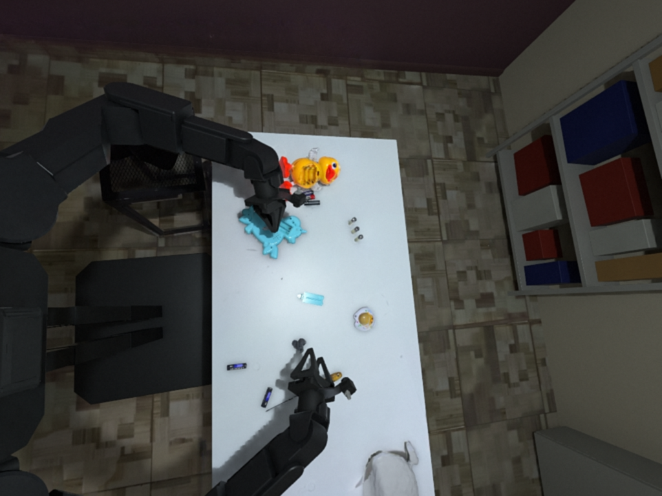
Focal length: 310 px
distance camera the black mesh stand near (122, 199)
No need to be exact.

In this image, the depth of the black mesh stand near (122, 199) is roughly 4 feet.

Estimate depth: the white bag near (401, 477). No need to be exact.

By my estimate, the white bag near (401, 477) is 3 feet from the camera.

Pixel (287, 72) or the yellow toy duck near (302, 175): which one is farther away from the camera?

Of the pair pixel (287, 72) and the yellow toy duck near (302, 175), the one farther out is pixel (287, 72).

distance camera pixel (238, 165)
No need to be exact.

Pixel (238, 165) sits 2 feet from the camera.

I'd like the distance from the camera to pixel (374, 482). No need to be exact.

The estimated depth of pixel (374, 482) from the camera is 3 feet.

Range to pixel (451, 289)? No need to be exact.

Pixel (451, 289) sits 7 feet from the camera.

